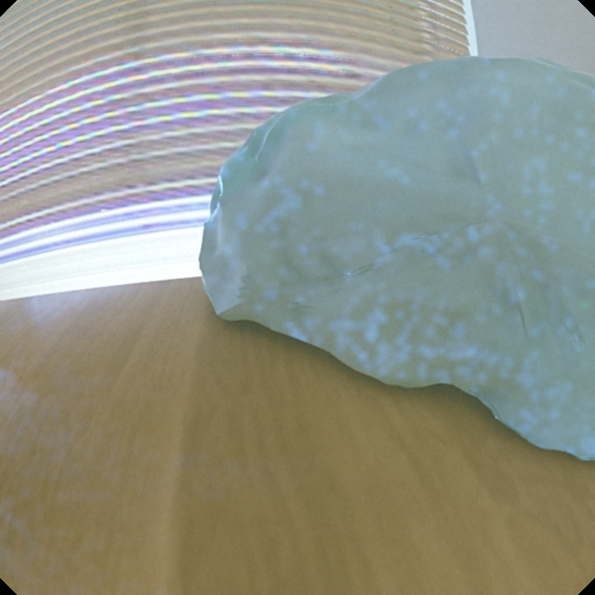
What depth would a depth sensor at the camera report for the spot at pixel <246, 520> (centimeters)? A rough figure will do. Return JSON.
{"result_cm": 6}
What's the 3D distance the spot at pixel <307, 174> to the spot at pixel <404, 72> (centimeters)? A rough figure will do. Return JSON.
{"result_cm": 8}
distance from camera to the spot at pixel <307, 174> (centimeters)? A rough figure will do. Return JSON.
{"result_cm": 12}
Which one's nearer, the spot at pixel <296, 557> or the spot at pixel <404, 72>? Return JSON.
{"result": "spot at pixel <296, 557>"}
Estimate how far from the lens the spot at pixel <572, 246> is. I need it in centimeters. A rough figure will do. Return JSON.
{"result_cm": 6}
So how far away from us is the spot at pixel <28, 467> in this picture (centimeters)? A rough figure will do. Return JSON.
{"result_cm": 6}
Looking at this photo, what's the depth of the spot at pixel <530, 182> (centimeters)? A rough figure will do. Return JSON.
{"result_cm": 7}
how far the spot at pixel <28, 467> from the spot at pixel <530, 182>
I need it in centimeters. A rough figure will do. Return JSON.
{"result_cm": 22}
